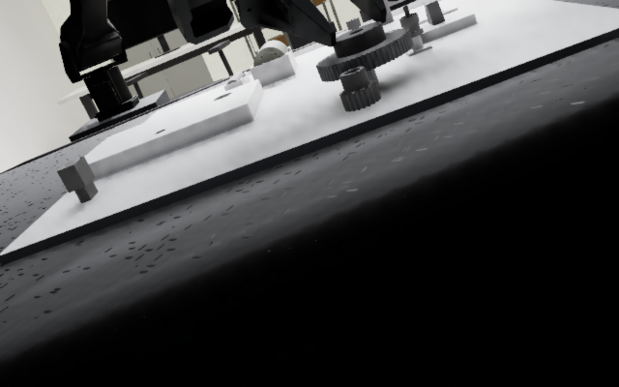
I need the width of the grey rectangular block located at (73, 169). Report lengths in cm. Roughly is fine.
2 centimeters
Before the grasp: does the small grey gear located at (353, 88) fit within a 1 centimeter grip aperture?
no
